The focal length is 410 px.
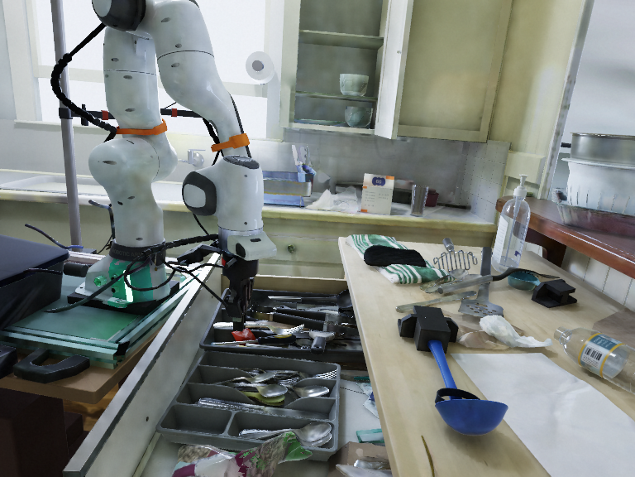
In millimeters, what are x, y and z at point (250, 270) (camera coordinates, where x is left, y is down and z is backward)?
(133, 63, -820)

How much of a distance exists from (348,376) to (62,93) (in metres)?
0.862

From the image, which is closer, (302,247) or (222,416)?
(222,416)

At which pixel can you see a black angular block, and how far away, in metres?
(557,290), 0.934 metres

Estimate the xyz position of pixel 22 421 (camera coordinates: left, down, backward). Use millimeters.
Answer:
(754, 467, -1061)

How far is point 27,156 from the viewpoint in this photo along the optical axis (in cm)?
217.1

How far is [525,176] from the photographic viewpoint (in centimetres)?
109.9

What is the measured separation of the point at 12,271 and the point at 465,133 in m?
1.759

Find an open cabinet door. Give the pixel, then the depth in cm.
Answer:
(391, 59), 161.5 cm

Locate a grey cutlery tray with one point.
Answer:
[180, 410]

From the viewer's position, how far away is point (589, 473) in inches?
18.68

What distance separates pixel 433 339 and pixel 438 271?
0.373m

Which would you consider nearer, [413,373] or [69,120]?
[413,373]

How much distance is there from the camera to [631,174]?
96.5cm

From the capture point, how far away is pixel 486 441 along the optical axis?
0.515 m

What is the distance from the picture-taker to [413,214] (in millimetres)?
1876

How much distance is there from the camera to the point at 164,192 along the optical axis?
1.917 meters

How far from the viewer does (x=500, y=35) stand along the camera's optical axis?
178.7cm

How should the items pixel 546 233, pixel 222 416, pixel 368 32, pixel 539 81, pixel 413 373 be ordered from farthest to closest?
pixel 368 32, pixel 539 81, pixel 546 233, pixel 222 416, pixel 413 373

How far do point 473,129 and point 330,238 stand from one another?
831 mm
